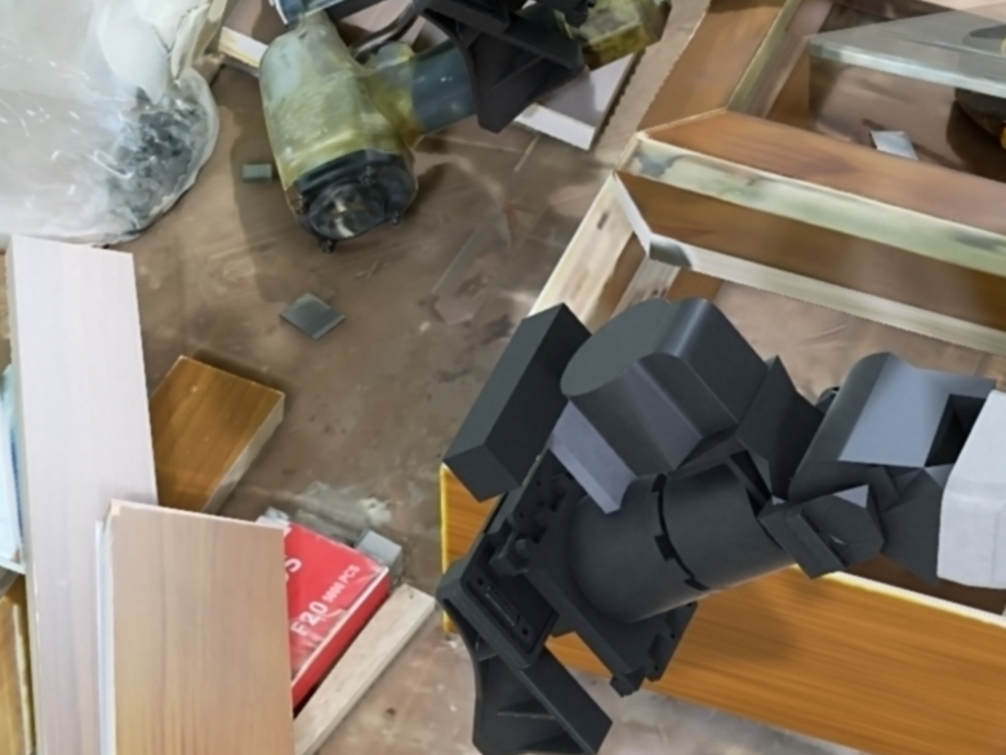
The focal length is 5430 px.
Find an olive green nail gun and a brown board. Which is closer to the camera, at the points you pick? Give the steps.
Olive green nail gun: at (321, 156), depth ≈ 284.7 cm
Brown board: at (188, 718), depth ≈ 257.7 cm
Comparison: 257.7 < 284.7
Closer: brown board
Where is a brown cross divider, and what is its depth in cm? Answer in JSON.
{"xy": [886, 212], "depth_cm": 272.4}
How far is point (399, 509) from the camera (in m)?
2.737
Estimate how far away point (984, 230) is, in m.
2.711
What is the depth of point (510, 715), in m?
2.317
